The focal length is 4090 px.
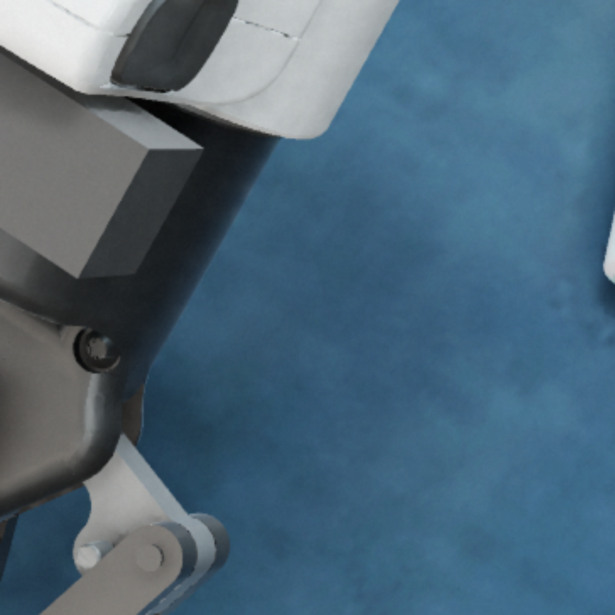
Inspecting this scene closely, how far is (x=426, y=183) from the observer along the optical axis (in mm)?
929

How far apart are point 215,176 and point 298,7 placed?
40 millimetres

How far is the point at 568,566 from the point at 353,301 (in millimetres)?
79

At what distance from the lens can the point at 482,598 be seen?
0.887 meters

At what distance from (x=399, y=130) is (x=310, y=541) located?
0.102m

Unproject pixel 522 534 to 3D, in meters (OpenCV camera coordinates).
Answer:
(0.047, 0.050, 0.893)

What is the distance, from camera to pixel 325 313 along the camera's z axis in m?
0.917

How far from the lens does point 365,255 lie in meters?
0.922

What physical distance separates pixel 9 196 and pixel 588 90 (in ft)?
0.919

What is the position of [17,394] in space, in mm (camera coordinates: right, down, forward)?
(-53, 16, 756)

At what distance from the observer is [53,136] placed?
0.679 m

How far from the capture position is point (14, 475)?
2.483ft

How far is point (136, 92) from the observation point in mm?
692

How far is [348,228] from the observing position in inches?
36.43

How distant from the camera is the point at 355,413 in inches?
35.70

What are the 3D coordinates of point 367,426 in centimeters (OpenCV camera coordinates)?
(1.3, 2.6, 90.5)
